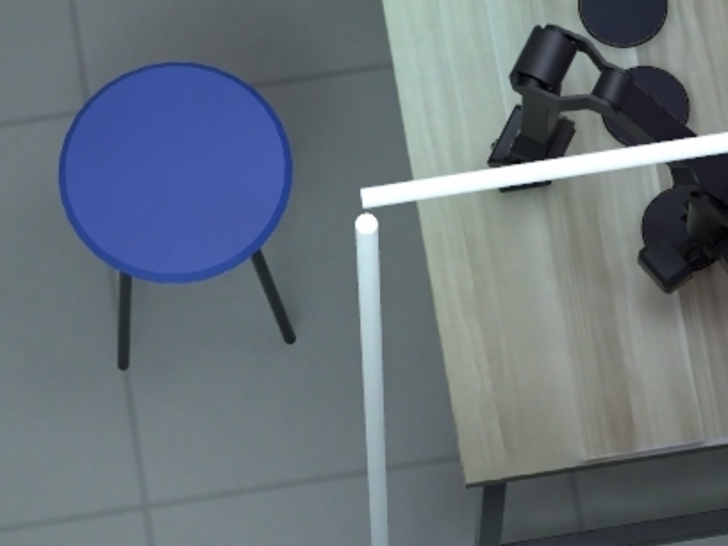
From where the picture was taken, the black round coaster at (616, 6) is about 4.58 meters away.
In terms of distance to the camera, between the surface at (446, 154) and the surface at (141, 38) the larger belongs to the surface at (141, 38).
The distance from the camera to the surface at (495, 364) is 4.45 meters.
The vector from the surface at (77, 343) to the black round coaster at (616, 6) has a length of 1.07 meters.
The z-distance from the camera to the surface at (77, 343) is 5.24 meters.
